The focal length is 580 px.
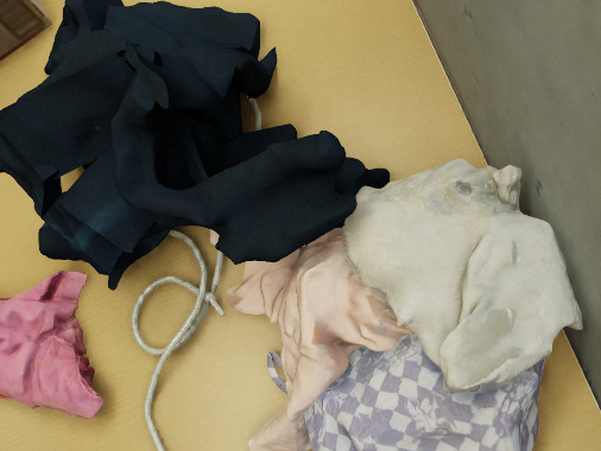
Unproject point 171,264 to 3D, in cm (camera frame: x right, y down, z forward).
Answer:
(-14.0, 4.3, 63.3)

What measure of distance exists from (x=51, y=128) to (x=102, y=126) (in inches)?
1.69

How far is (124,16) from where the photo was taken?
2.203 feet

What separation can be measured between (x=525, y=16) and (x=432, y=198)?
0.523 feet

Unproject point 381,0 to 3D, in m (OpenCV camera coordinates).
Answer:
(0.095, -0.259, 0.689)

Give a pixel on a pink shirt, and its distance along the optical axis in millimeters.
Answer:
(33, 329), 609 millimeters

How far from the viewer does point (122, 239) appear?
528 mm

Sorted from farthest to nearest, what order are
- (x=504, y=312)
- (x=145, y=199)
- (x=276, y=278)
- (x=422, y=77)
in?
1. (x=422, y=77)
2. (x=276, y=278)
3. (x=145, y=199)
4. (x=504, y=312)

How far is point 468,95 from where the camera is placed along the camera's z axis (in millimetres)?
590

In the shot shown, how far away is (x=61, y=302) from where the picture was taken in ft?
2.08

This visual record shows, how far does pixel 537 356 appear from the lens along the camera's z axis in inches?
16.73

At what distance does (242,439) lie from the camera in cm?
54.8

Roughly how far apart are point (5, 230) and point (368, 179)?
1.457 ft

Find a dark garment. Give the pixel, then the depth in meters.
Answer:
[127, 61], 0.497 meters

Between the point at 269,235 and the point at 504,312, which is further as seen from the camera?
the point at 269,235

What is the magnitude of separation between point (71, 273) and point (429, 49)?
0.47 meters

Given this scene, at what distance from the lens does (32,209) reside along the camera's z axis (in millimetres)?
703

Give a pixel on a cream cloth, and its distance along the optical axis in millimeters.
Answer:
(450, 228), 474 millimeters

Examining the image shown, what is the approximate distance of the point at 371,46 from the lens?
671mm

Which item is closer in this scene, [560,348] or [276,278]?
[560,348]
